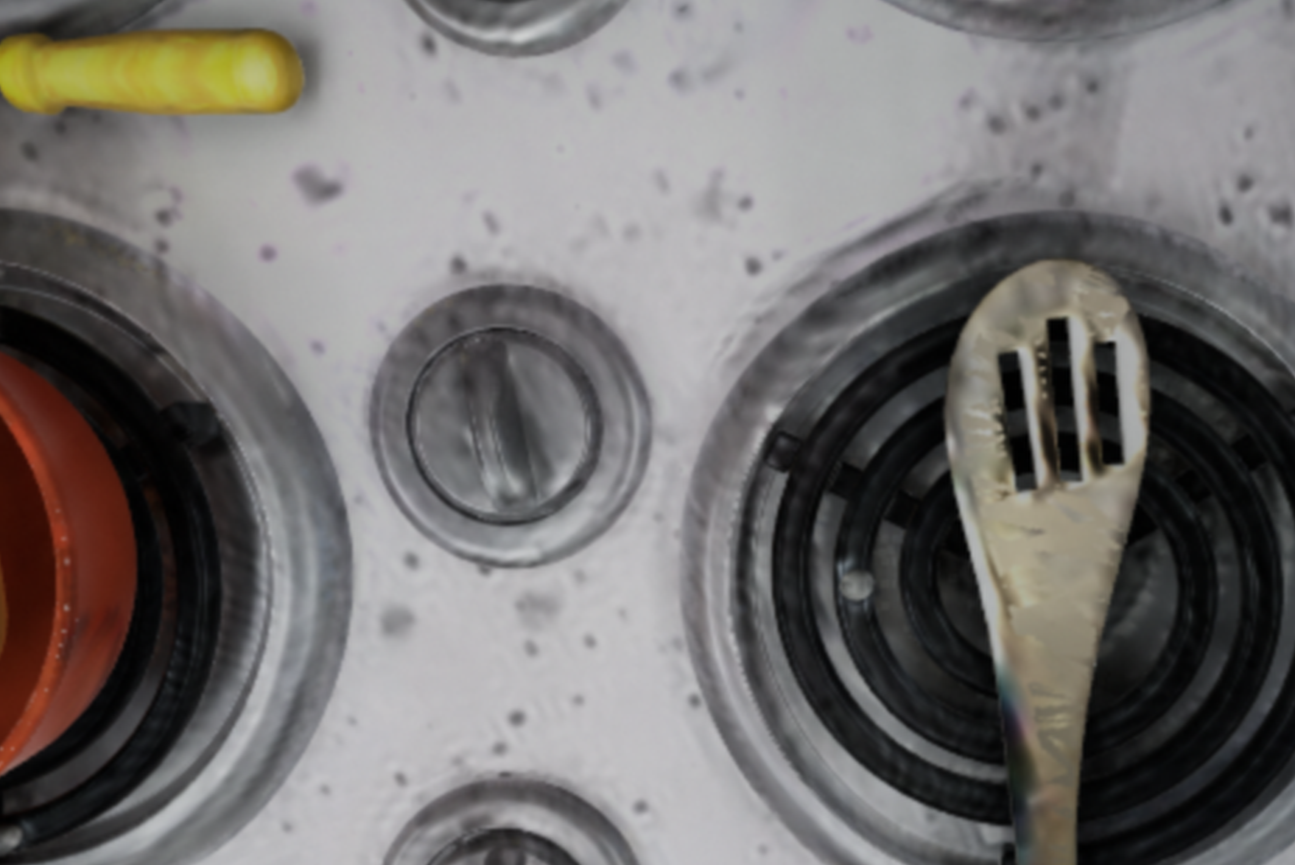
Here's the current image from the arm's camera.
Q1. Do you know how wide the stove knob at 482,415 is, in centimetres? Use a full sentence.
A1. The estimated width of the stove knob at 482,415 is 3.5cm.

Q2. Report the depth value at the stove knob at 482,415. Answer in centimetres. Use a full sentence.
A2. Along the camera's viewing axis, the stove knob at 482,415 is 23.6cm out.

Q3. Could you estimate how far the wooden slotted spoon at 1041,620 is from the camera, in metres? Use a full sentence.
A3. The depth of the wooden slotted spoon at 1041,620 is 0.233m.

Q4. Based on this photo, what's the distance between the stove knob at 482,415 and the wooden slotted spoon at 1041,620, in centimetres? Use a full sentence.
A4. Measured in 3D, the distance from the stove knob at 482,415 to the wooden slotted spoon at 1041,620 is 10.4cm.

